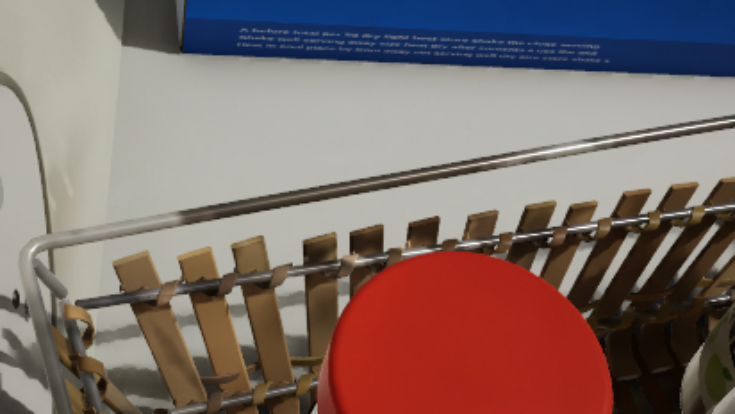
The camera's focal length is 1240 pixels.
[INFO] more distant of point column 350, row 190 / point column 184, row 166: point column 184, row 166
[INFO] range to point column 4, row 332: 342 mm
[INFO] depth to point column 493, row 40: 484 mm
[INFO] point column 66, row 250 depth: 393 mm
[INFO] depth to point column 379, row 70: 488 mm
[INFO] depth at point column 445, row 366: 271 mm
[INFO] measured distance point column 379, row 70 to point column 66, row 250: 153 mm
